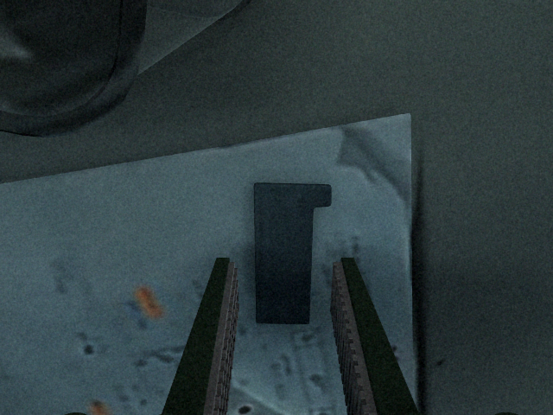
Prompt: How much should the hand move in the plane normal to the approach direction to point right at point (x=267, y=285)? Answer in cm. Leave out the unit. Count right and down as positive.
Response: -0.7, 1.1

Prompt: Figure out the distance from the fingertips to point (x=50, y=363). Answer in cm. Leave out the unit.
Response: 12.2

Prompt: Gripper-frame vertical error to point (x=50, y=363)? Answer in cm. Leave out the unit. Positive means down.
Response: 5.6

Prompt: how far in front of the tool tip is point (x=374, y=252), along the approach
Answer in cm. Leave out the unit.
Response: 2.0

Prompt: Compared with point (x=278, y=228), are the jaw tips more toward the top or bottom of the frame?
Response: Bottom.

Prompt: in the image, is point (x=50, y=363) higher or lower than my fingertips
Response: Lower.

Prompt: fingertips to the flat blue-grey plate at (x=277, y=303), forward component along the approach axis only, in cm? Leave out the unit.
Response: 1.7

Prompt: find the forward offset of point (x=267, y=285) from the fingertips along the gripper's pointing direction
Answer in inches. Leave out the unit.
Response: 0.7

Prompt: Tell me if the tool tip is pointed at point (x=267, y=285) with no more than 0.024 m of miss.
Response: Yes.

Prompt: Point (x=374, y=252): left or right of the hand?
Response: right

